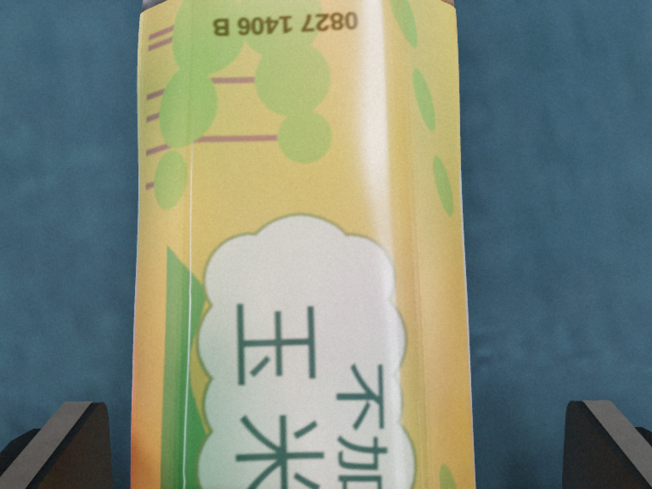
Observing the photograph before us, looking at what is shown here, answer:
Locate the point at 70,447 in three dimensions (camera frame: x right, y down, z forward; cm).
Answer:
(-4.1, 3.3, 12.5)

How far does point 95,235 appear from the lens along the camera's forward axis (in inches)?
7.24

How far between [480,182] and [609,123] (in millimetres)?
34

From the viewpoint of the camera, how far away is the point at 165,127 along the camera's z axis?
0.435 ft

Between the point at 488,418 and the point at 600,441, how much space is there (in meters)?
0.054

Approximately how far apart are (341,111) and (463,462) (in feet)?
0.202

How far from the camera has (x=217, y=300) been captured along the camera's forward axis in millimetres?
123

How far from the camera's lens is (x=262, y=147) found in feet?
0.416

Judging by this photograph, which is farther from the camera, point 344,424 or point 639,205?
point 639,205

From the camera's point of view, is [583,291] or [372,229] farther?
[583,291]

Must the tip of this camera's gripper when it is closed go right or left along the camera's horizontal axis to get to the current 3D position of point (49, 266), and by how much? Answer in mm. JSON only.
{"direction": "left", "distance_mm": 67}

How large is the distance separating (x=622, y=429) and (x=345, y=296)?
0.167 feet

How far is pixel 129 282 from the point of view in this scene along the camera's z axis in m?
0.183

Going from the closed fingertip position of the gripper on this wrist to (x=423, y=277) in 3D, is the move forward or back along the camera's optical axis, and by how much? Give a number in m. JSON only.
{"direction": "back", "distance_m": 0.026}

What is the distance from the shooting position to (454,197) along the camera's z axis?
13.6cm

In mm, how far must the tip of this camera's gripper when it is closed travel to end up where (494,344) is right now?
49

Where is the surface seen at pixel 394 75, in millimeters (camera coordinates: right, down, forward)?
(11, -28, 128)

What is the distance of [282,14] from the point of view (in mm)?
130

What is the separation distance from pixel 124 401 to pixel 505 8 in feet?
0.430

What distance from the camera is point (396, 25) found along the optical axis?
13.0cm

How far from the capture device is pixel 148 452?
0.127 metres

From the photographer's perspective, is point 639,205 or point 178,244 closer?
point 178,244

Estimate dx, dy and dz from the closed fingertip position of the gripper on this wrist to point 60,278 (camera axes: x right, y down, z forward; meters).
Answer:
(-0.064, -0.029, 0.031)

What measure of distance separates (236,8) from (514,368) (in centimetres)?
10.3

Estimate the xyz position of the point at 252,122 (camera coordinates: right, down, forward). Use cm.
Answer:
(-1.2, -2.0, 12.8)
